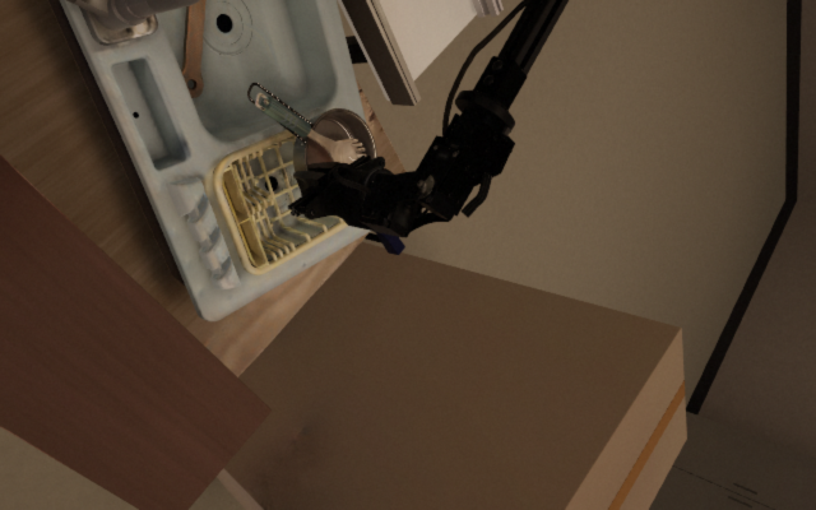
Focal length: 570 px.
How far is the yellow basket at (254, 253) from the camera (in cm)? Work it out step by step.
True span: about 13.4 cm
Edge pixels: (240, 149), (299, 253)
Span in the image = sqrt((299 - 240)^2 + (253 - 149)^2) = 120 px
Depth = focal length * true span / span in the image = 570 * 13.4 / 120 = 63.6 cm
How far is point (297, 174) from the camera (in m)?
0.55
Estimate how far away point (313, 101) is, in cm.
65.1
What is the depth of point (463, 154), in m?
0.43
